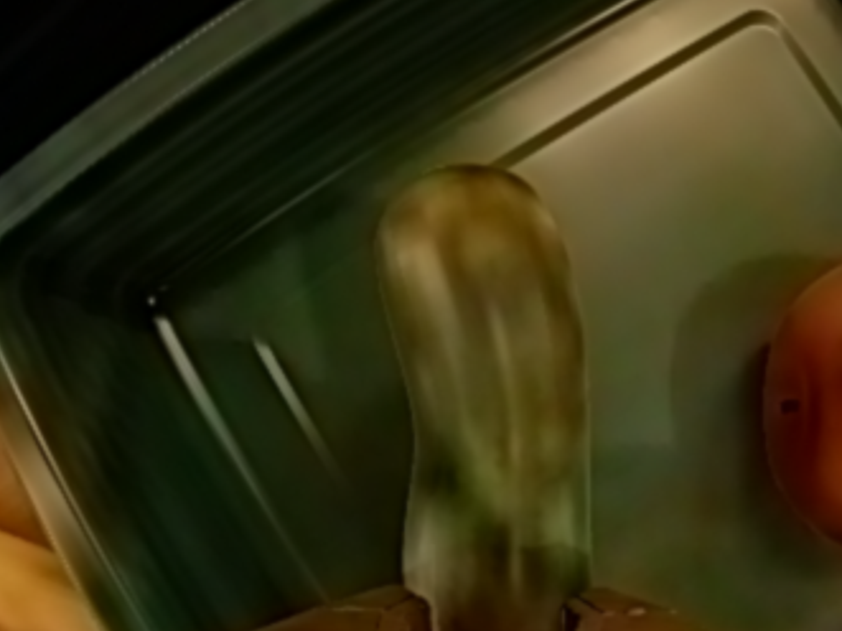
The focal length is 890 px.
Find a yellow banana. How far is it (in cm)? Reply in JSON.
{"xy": [41, 586], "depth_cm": 22.5}
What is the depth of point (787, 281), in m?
0.244
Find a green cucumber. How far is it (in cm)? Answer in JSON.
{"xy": [522, 423], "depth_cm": 14.7}
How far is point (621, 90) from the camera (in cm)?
24.8
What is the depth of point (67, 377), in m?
0.194
